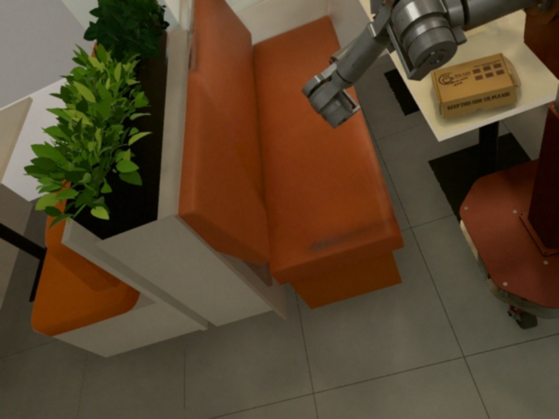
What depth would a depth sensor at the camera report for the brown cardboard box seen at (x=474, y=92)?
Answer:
approx. 1.17 metres
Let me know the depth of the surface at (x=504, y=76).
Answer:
approx. 1.17 metres
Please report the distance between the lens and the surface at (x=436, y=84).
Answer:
approx. 1.24 metres
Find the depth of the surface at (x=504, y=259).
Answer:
approx. 1.36 metres
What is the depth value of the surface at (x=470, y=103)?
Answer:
approx. 1.17 metres
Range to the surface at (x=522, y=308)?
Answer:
approx. 1.34 metres
